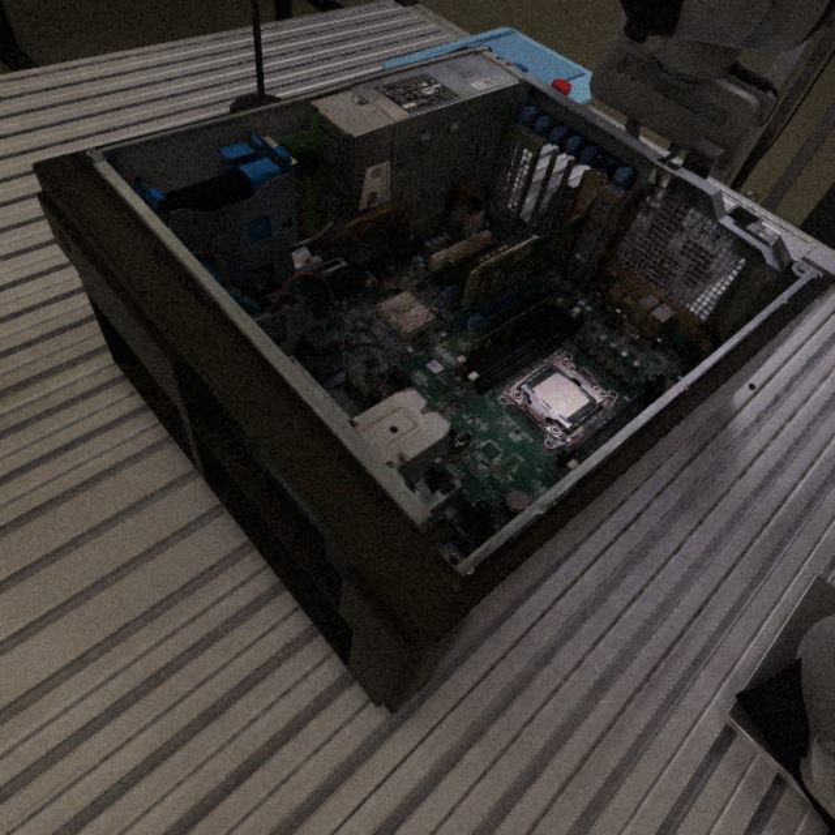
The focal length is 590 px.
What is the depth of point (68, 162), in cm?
40.9
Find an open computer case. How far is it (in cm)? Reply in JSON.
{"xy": [385, 453], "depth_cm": 38.8}
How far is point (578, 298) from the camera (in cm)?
63.2
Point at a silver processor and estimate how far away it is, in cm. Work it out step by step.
Location: (556, 398)
Edge pixels: (538, 375), (582, 413)
Size in the image = sqrt((582 - 538)^2 + (413 - 375)^2) = 58 px
Physical size: about 5.3 cm
Distance from the camera = focal length * physical size / size in the image = 590 * 5.3 / 58 = 53.9 cm
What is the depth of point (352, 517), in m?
0.282
